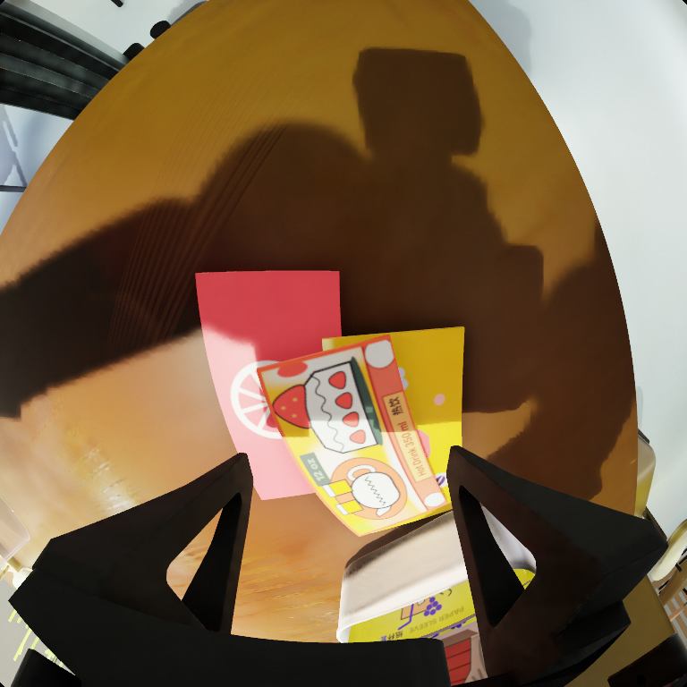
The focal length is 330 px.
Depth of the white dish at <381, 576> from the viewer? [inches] about 6.1 in
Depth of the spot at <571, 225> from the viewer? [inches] about 4.6 in
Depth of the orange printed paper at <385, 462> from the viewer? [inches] about 5.8 in
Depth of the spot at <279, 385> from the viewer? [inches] about 5.3 in
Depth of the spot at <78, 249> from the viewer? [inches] about 4.7 in
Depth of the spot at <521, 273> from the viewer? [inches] about 4.9 in
